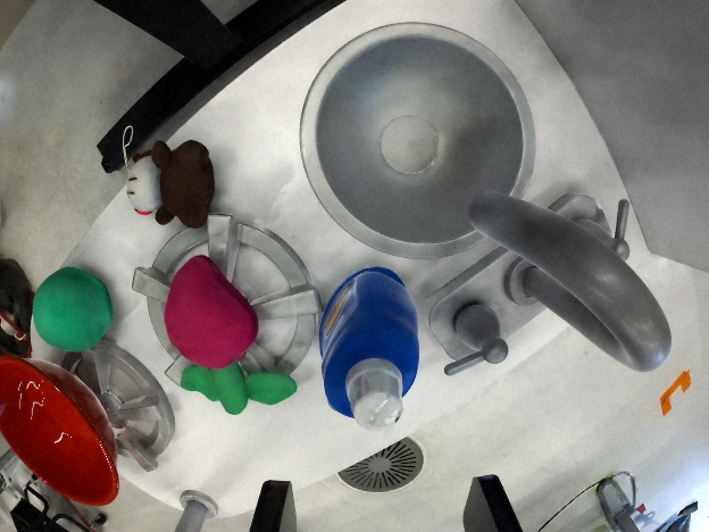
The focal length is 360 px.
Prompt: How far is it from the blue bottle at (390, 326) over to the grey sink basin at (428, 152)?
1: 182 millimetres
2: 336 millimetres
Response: 1

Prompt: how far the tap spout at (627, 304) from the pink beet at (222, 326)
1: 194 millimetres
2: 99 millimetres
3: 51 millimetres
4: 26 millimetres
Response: 1

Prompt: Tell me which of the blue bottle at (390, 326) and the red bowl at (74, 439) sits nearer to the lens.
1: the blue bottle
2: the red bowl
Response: 1

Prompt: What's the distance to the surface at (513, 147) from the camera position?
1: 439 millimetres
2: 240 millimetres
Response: 2

